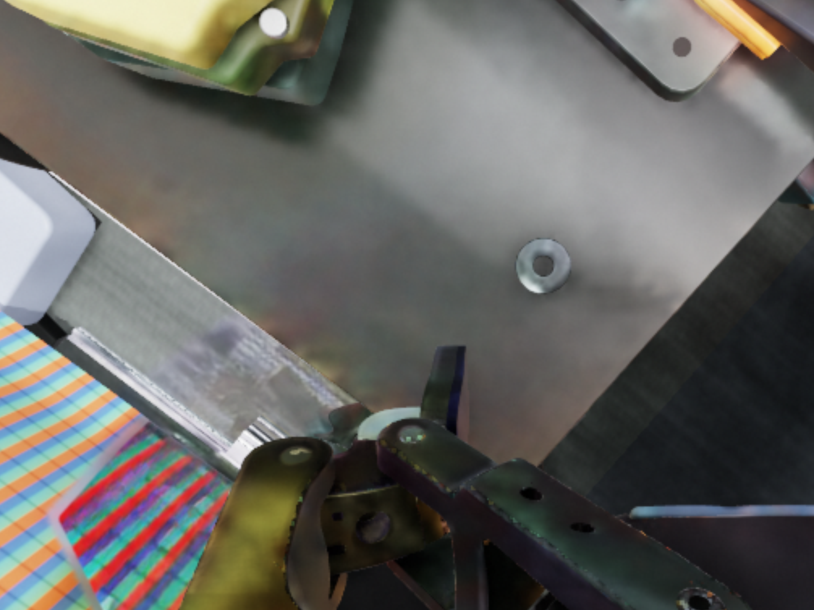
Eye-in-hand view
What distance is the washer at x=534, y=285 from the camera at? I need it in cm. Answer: 22.5 centimeters.
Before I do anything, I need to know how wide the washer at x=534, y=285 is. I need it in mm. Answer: 19 millimeters wide.
